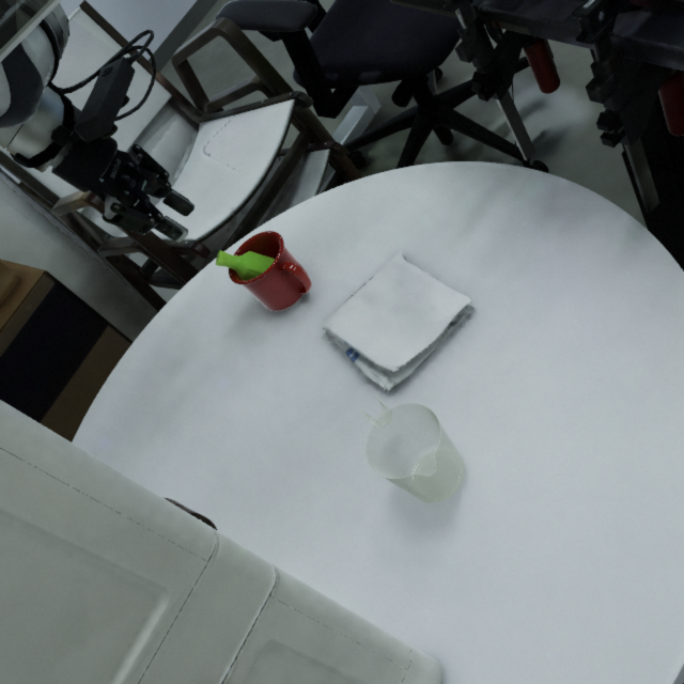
Estimate the camera's range to point 488,226. A rough figure will do. Tell me briefly.
37 in.
distance camera the clear measuring cup @ 422,441
A rough figure will do. Tell me briefly.
Its depth is about 31 in.
Distance of the red mug @ 294,283 from camera < 20 in? Write 1 for yes and 0 for no.
0
Order point 139,569 and the white folded cloth @ 398,333 by distance to the camera: which is closest? Tell me briefly.
Pretty sure it's point 139,569.
What's the as-the-crow-flies distance from point 488,226 to the clear measuring cup @ 422,441? A rough figure will do. Tell me briefly.
12 in or so.
Which lies at a shorter distance from the camera: point 539,78 or point 347,165? Tell me briefly.
Looks like point 539,78.
If I'm looking through this camera, how far away is point 455,678? A rough figure will do. Tell me briefly.
Its depth is about 26 in.
Can you tell how far point 5,255 is from the camera? A rough figure will do. Tell me briefly.
It's about 72 in away.
